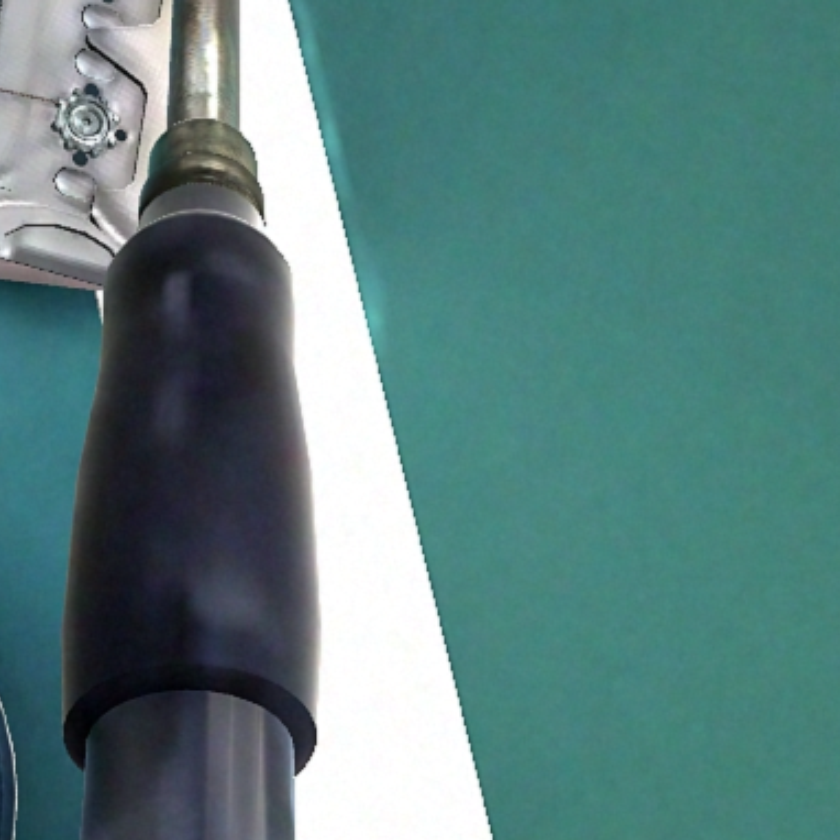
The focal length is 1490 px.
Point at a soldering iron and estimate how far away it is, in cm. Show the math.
Position in the image: (177, 577)
Edges: (61, 631), (322, 636)
Apparent size = √((322 - 61)² + (636 - 631)²) = 261 px
True size ≈ 2.1 cm
Depth = focal length × true size / apparent size = 1490 × 2.1 / 261 = 12.0 cm
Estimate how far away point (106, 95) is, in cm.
24.8
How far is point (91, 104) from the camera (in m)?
0.246
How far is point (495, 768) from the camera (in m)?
0.271
